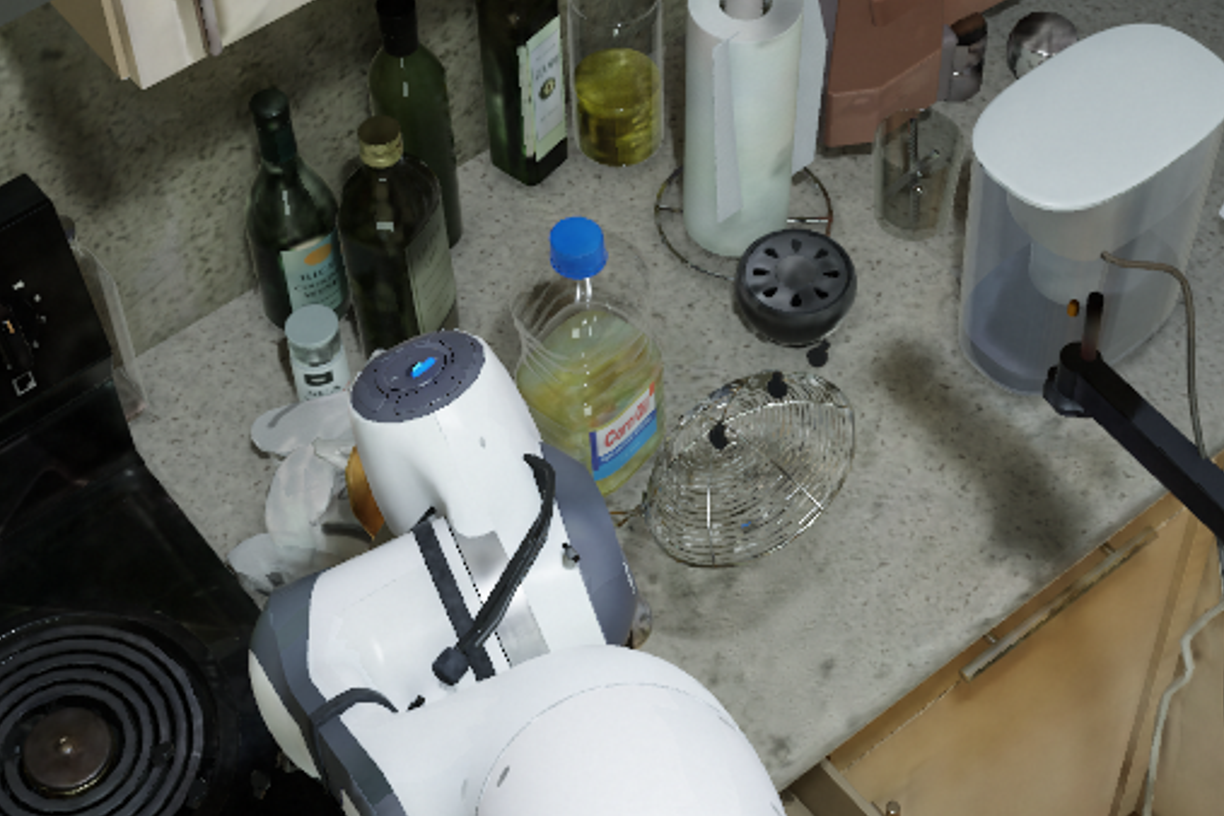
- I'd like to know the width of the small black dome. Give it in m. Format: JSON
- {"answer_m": 0.1}
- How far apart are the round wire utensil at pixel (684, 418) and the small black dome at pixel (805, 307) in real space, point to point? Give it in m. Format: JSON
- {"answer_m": 0.3}
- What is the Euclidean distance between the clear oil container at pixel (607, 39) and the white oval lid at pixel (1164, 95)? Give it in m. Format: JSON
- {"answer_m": 0.5}
